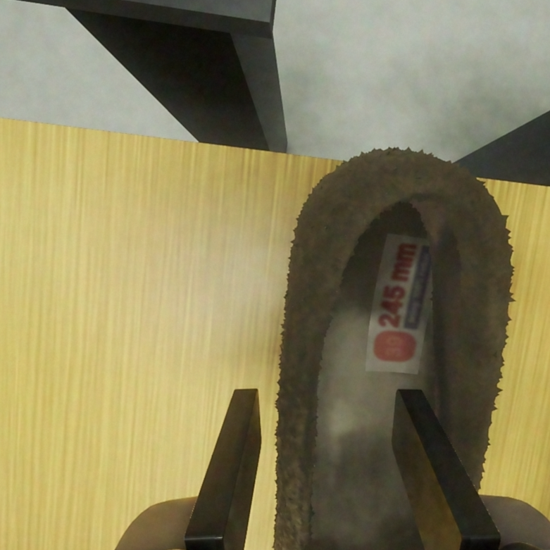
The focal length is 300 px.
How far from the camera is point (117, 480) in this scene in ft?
0.603

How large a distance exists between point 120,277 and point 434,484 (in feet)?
0.546

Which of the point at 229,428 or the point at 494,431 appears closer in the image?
the point at 229,428

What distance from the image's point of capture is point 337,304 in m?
0.125

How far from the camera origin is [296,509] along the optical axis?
4.10 inches

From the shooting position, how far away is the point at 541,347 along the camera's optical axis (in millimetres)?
152

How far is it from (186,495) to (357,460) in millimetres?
107

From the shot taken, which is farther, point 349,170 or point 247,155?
point 247,155

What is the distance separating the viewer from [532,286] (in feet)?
0.488

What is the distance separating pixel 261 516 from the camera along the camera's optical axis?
0.178 meters

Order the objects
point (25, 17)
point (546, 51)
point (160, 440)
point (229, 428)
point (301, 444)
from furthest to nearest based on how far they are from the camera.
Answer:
1. point (25, 17)
2. point (546, 51)
3. point (160, 440)
4. point (301, 444)
5. point (229, 428)

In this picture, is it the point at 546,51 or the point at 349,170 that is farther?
the point at 546,51

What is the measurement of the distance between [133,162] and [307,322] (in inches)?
5.28

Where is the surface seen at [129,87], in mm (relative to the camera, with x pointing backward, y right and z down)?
(-896, -407, -538)

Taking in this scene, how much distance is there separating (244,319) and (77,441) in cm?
11.9

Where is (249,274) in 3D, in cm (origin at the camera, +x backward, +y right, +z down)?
(-16.4, -1.2, 0.0)

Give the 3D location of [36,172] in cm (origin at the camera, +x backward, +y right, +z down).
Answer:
(-16.9, -12.2, -5.3)

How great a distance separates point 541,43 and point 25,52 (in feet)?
4.836

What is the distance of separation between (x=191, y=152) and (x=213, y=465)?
0.144 meters

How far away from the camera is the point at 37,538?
0.630 ft

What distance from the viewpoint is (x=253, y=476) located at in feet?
0.262

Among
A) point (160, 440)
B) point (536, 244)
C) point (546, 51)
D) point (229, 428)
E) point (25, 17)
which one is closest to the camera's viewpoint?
point (229, 428)

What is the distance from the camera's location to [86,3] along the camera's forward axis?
15.9 cm
